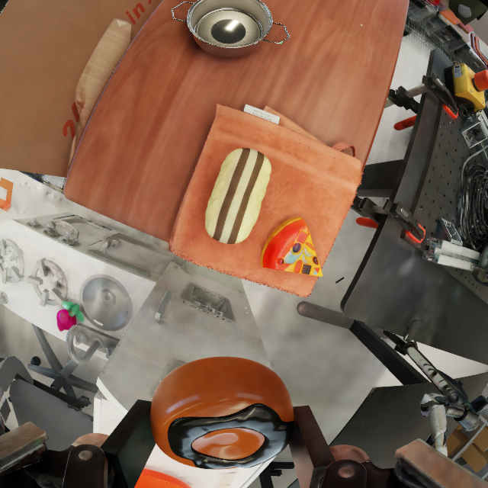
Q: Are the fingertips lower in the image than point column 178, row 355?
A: yes
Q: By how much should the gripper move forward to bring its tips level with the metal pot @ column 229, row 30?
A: 121 mm
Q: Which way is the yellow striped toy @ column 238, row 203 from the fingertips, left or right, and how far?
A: right by 4 mm
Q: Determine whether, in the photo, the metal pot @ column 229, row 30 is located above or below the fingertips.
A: above
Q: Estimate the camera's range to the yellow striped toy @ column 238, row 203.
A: 204 mm
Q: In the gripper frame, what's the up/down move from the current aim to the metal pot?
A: up by 350 mm
